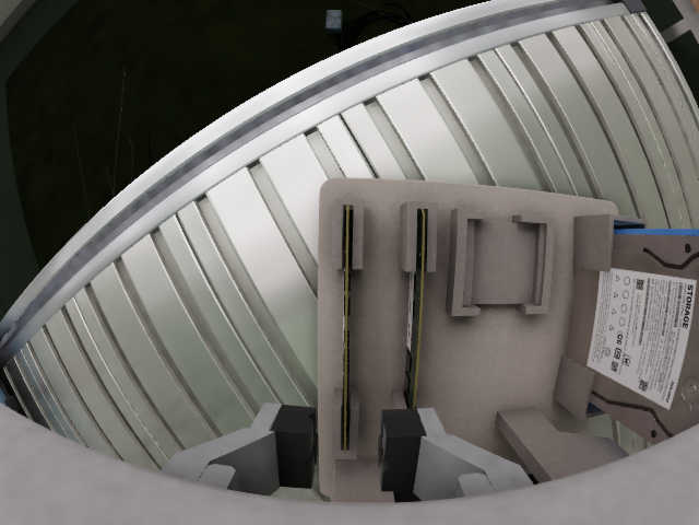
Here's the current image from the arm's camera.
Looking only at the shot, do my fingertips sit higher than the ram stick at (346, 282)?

no

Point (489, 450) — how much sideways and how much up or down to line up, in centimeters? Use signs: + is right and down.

9.8, 9.0

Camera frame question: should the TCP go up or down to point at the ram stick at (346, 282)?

up

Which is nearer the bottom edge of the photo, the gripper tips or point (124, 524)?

point (124, 524)

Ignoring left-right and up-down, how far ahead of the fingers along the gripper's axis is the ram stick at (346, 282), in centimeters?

6.8

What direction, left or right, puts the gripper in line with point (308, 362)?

left

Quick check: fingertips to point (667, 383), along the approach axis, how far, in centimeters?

1.0

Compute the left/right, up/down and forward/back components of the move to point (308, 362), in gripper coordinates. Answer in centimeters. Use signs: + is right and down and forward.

-2.6, 1.9, 10.6

